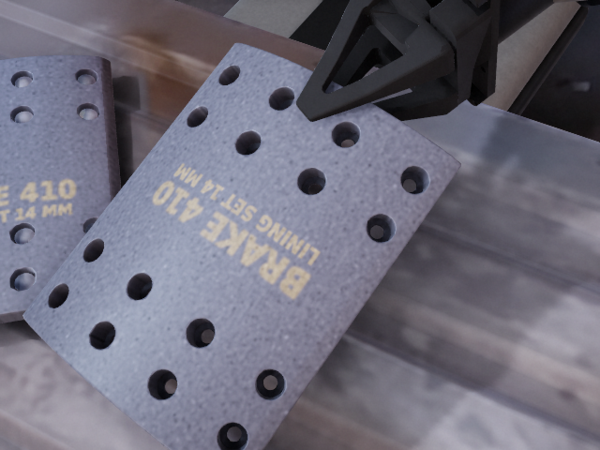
Question: Which object has the greater depth, pixel (x=347, y=170) or pixel (x=102, y=137)?
Answer: Pixel (x=102, y=137)

Question: Please compare the grey perforated brake lining plate @ (x=255, y=243) and pixel (x=120, y=144) and say which is nearer to the camera.
Answer: The grey perforated brake lining plate @ (x=255, y=243)

Question: Say the depth of pixel (x=200, y=110).
Answer: 0.411 m

Question: between pixel (x=525, y=280) and pixel (x=31, y=25) which is further from camera
Answer: Pixel (x=31, y=25)

Question: distance from the grey perforated brake lining plate @ (x=255, y=243) to pixel (x=102, y=137)?
Answer: 0.182 m

Question: depth of pixel (x=114, y=252)
Answer: 0.383 m

